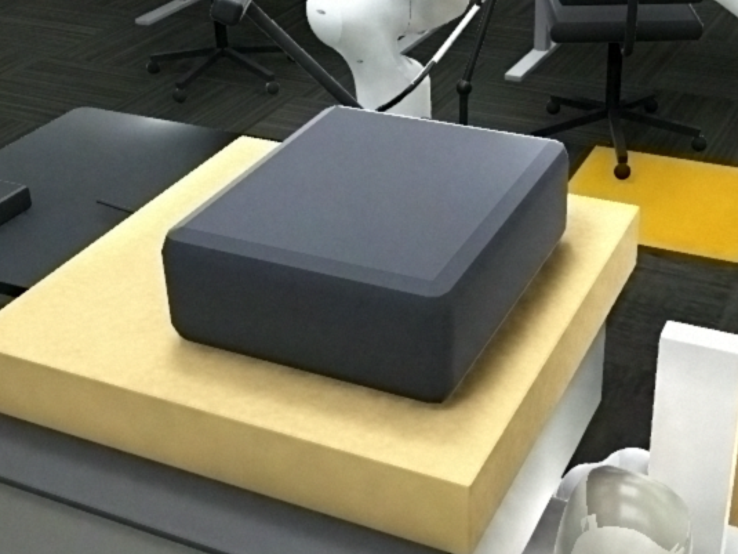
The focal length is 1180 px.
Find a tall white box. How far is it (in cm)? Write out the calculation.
Position in the image: (719, 368)
Edge pixels: (649, 443), (736, 455)
Size in the image = sqrt((736 - 649)^2 + (455 - 443)^2) = 88 px
Real size ≈ 5.8 cm
Depth = focal length * real size / size in the image = 1180 * 5.8 / 88 = 77.8 cm
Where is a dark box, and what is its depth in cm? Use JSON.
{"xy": [381, 256], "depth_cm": 59.1}
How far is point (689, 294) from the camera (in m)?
3.202
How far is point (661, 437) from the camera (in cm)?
81.8
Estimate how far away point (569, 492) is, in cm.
89.3
